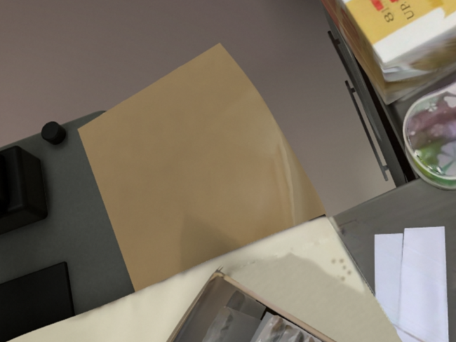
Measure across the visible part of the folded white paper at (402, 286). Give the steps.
Physical size ~ 6.3 cm
Edge pixels: (374, 288), (446, 285)
Apparent size = sqrt((446 - 374)**2 + (288 - 285)**2) = 72 px
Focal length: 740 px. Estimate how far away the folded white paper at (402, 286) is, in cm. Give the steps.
Distance = focal length * physical size / apparent size = 740 * 6.3 / 72 = 64.8 cm
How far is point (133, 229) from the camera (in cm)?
107.1
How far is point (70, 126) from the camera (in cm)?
146.2
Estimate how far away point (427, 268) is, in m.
0.664
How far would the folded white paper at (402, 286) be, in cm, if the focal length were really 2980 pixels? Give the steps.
Distance = focal length * physical size / apparent size = 2980 * 6.3 / 72 = 260.8 cm
